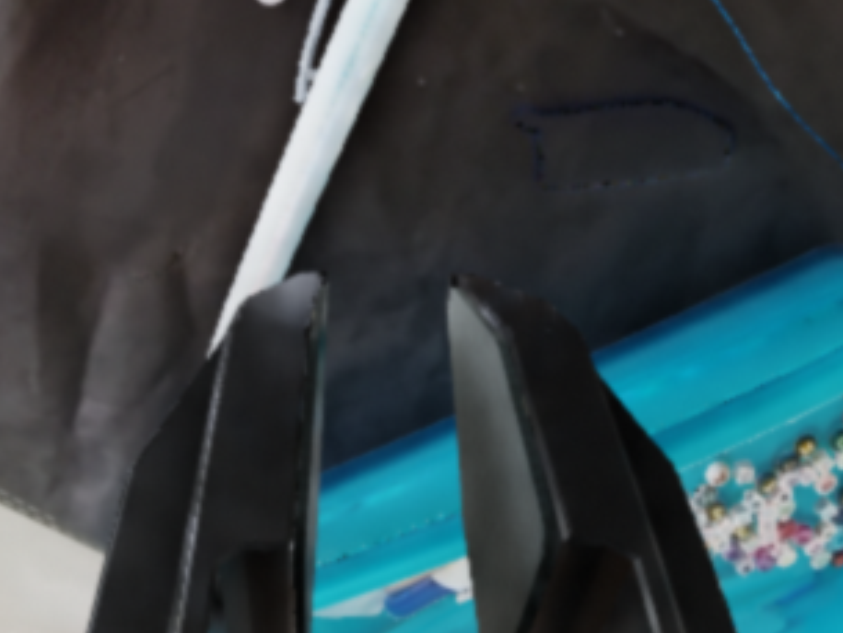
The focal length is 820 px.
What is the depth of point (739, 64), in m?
0.162
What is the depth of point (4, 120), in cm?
18.1
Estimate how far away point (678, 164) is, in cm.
17.1
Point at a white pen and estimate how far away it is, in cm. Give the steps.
Position in the image: (357, 31)
Edges: (298, 77), (360, 104)
Size in pixels = √((360 − 298)² + (104 − 77)²) = 68 px
Real size ≈ 1.4 cm
Distance from the camera = focal length × real size ÷ size in pixels = 820 × 1.4 ÷ 68 = 16.9 cm
